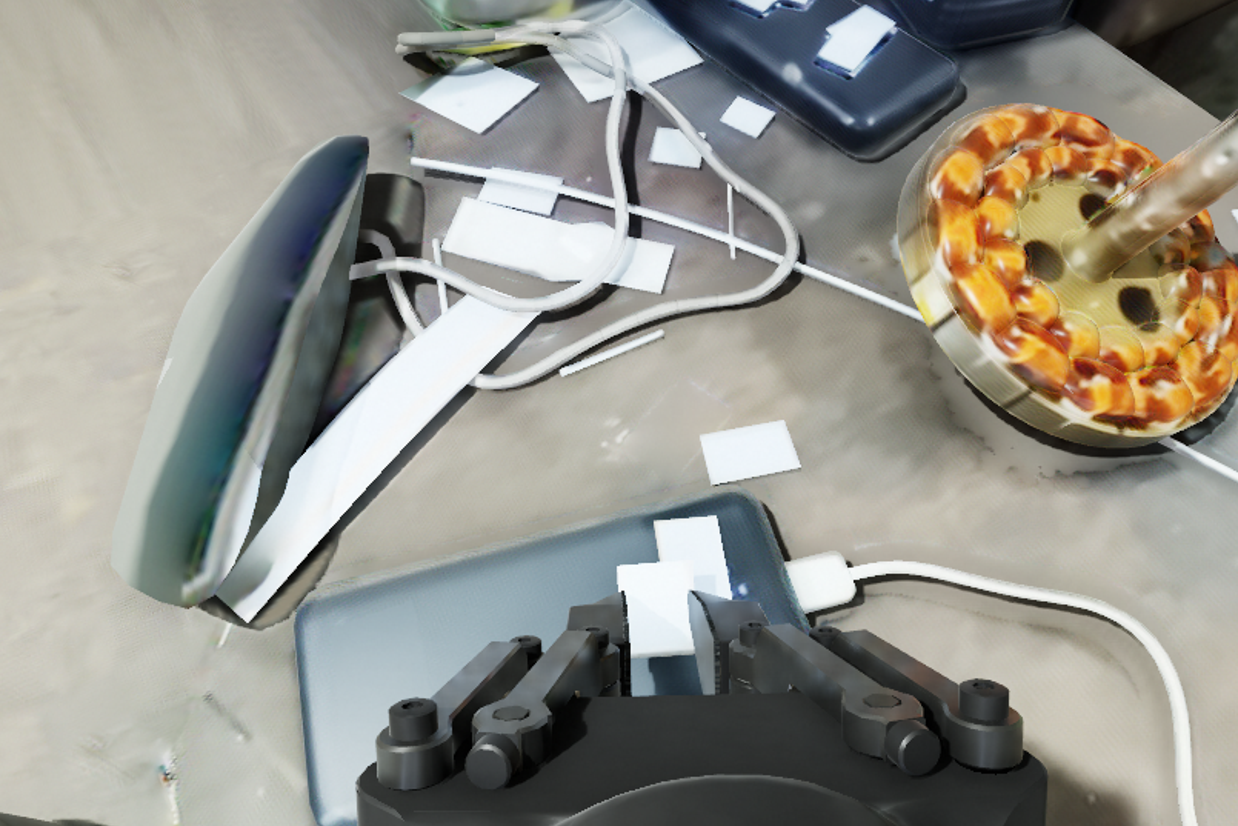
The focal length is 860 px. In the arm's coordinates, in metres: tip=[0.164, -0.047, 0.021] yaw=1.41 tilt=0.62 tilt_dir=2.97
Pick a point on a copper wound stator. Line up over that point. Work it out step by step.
Copper wound stator: pixel (1151, 311)
Where the gripper would land: (653, 619)
Gap right in the picture: about 0.173 m
Gap up in the picture: about 0.098 m
Picture right, in the arm's axes = (cos(yaw), sin(yaw)) = (cos(1.41), sin(1.41)) = (0.160, 0.987)
Picture up, in the arm's axes = (-sin(yaw), cos(yaw)) = (-0.987, 0.160)
Move = gap right * picture right + gap up * picture up = 0.173 * (0.160, 0.987) + 0.098 * (-0.987, 0.160) = (-0.069, 0.186) m
Goal = tip + move = (0.164, -0.047) + (-0.069, 0.186) = (0.095, 0.139) m
Distance to move = sqrt((-0.069)^2 + 0.186^2) = 0.198 m
Lined up already (within 0.02 m)? 0.198 >= 0.02, so no
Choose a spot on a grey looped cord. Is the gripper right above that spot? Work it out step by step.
Grey looped cord: pixel (486, 39)
Where the gripper would land: (653, 619)
Gap right in the picture: about -0.058 m
Gap up in the picture: about 0.248 m
Picture right, in the arm's axes = (cos(yaw), sin(yaw)) = (cos(1.41), sin(1.41)) = (0.160, 0.987)
Picture up, in the arm's axes = (-sin(yaw), cos(yaw)) = (-0.987, 0.160)
Move = gap right * picture right + gap up * picture up = -0.058 * (0.160, 0.987) + 0.248 * (-0.987, 0.160) = (-0.254, -0.018) m
Goal = tip + move = (0.164, -0.047) + (-0.254, -0.018) = (-0.090, -0.065) m
Distance to move = sqrt((-0.254)^2 + (-0.018)^2) = 0.255 m
Lined up (within 0.02 m)? 0.255 >= 0.02, so no
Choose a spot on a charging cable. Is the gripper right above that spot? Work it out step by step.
Charging cable: pixel (832, 585)
Where the gripper would land: (653, 619)
Gap right in the picture: about 0.054 m
Gap up in the picture: about 0.009 m
Picture right, in the arm's axes = (cos(yaw), sin(yaw)) = (cos(1.41), sin(1.41)) = (0.160, 0.987)
Picture up, in the arm's axes = (-sin(yaw), cos(yaw)) = (-0.987, 0.160)
Move = gap right * picture right + gap up * picture up = 0.054 * (0.160, 0.987) + 0.009 * (-0.987, 0.160) = (0.000, 0.055) m
Goal = tip + move = (0.164, -0.047) + (0.000, 0.055) = (0.164, 0.008) m
Distance to move = sqrt(0.000^2 + 0.055^2) = 0.055 m
Lined up (within 0.02 m)? 0.055 >= 0.02, so no
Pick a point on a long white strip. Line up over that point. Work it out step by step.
Long white strip: pixel (265, 566)
Where the gripper would land: (653, 619)
Gap right in the picture: about -0.116 m
Gap up in the picture: about 0.022 m
Picture right, in the arm's axes = (cos(yaw), sin(yaw)) = (cos(1.41), sin(1.41)) = (0.160, 0.987)
Picture up, in the arm's axes = (-sin(yaw), cos(yaw)) = (-0.987, 0.160)
Move = gap right * picture right + gap up * picture up = -0.116 * (0.160, 0.987) + 0.022 * (-0.987, 0.160) = (-0.040, -0.111) m
Goal = tip + move = (0.164, -0.047) + (-0.040, -0.111) = (0.124, -0.158) m
Distance to move = sqrt((-0.040)^2 + (-0.111)^2) = 0.118 m
Lined up already (within 0.02 m)? 0.118 >= 0.02, so no
